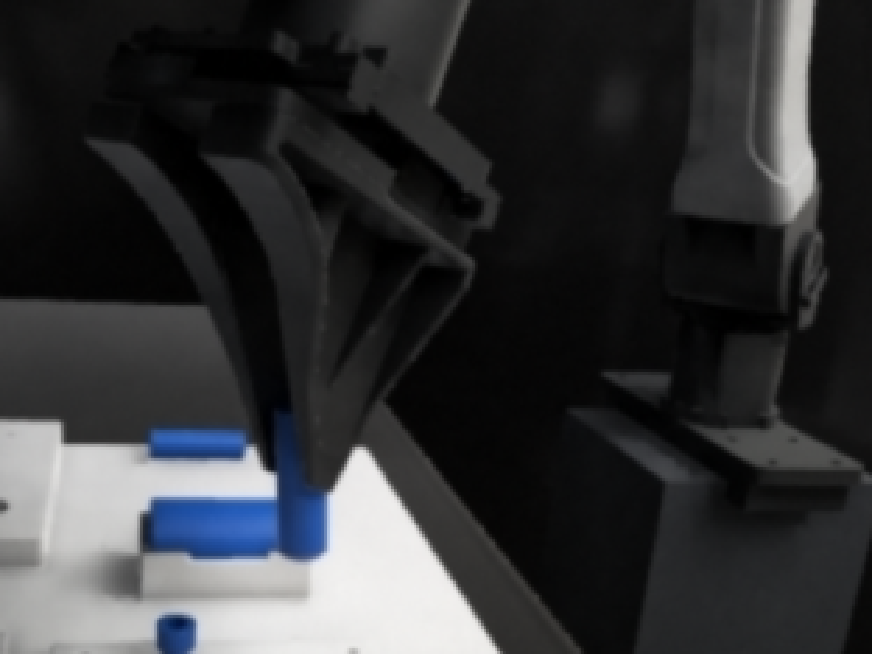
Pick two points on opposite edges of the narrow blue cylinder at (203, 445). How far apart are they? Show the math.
True size ≈ 5.1 cm
Endpoints: (148, 445), (245, 445)
Apparent size = 245 - 148 = 97 px
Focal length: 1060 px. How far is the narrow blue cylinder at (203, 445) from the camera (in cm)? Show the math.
Depth = focal length × true size / apparent size = 1060 × 5.1 / 97 = 55.7 cm
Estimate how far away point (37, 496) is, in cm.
46.0
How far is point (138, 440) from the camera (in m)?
0.601
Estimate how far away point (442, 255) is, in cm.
29.7
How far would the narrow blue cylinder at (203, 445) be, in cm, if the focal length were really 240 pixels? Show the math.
Depth = focal length × true size / apparent size = 240 × 5.1 / 97 = 12.6 cm
